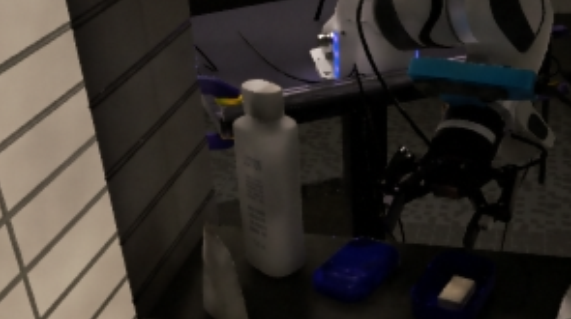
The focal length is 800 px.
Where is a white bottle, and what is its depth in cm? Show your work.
Location: (264, 159)
Edge pixels: (262, 79), (274, 276)
Size in the image = sqrt((274 - 262)^2 + (276 - 79)^2) = 197 px
Real size ≈ 22.6 cm
Depth = focal length * real size / size in the image = 800 * 22.6 / 197 = 91.8 cm
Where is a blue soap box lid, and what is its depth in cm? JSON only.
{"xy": [360, 277], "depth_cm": 89.1}
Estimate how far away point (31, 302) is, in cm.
94.6
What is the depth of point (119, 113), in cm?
79.0
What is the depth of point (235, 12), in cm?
175.0
